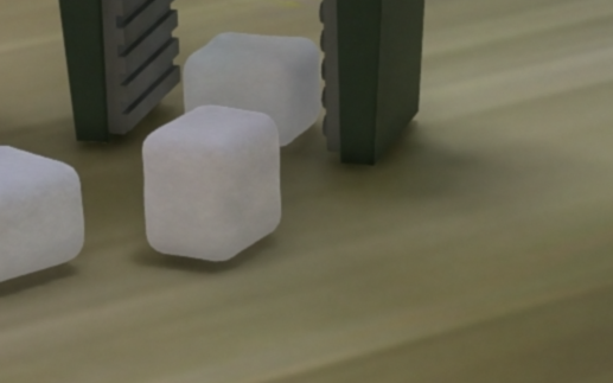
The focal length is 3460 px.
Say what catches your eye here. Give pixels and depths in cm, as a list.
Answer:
- sugar cube (187, 168): 42.7 cm

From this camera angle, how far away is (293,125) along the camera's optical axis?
47.8 cm

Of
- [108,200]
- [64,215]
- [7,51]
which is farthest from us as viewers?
[7,51]

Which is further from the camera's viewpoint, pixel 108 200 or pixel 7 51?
pixel 7 51

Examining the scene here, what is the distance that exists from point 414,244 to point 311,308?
0.03 m

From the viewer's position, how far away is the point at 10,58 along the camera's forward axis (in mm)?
527

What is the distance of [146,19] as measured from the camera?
48.4 cm

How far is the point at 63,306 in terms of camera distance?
41.8cm

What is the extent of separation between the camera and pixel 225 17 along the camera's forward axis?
54.9 centimetres

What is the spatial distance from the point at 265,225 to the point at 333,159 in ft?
0.13

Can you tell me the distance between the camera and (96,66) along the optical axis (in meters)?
0.48

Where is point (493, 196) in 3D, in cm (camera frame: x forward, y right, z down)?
(45.8, 2.5, 0.1)

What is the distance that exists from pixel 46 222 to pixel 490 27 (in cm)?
13.5

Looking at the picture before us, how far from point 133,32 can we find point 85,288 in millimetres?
65

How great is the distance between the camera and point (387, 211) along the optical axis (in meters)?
0.45

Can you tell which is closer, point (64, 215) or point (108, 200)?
point (64, 215)

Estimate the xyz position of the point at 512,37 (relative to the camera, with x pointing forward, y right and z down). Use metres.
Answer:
(0.535, 0.032, -0.024)

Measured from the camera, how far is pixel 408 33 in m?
0.48
